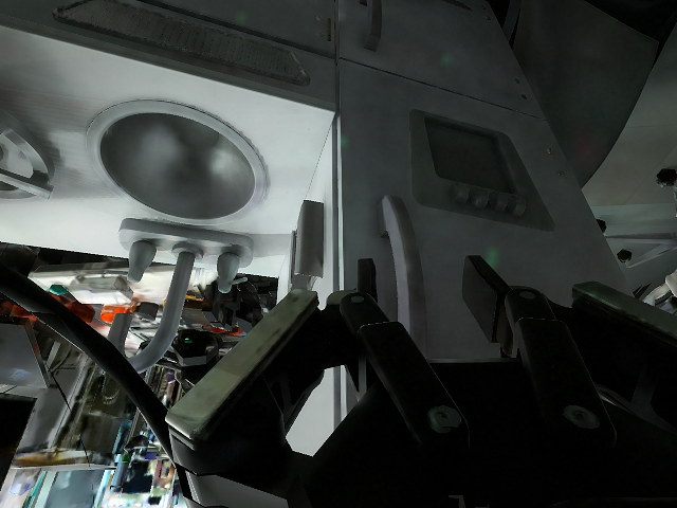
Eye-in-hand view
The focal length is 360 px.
(1) How far do you reckon the toy sink basin at pixel (x=203, y=160) is from the tap knob at pixel (x=143, y=255)?
Options: 197 mm | 131 mm
Solution: 131 mm
(2) How far do you reckon the spot at (x=381, y=158) is from the tap spout at pixel (x=122, y=329)?
Options: 358 mm | 201 mm
Solution: 358 mm
(3) How far do you reckon the spot at (x=298, y=124) is from the spot at (x=447, y=196)?
Options: 81 mm | 46 mm | 141 mm
Solution: 141 mm
(4) How far do you reckon the spot at (x=639, y=450) is from the spot at (x=124, y=144)?
Options: 938 mm | 434 mm
Solution: 434 mm
